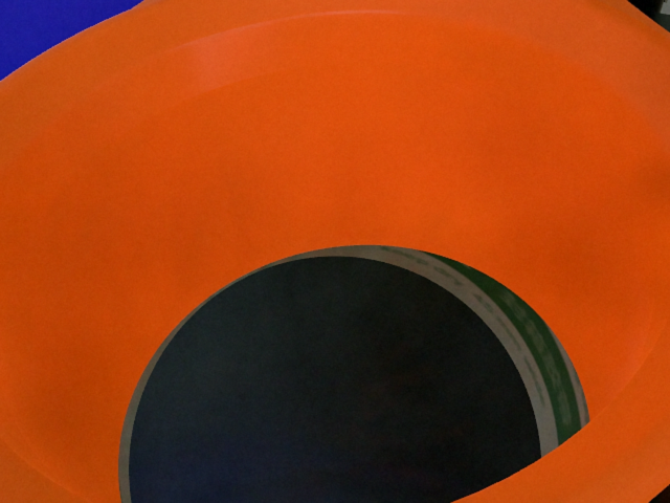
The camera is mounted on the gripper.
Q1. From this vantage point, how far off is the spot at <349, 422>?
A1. 0.180 m

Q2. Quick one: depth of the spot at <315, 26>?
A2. 0.096 m

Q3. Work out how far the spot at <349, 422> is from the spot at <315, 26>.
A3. 0.110 m

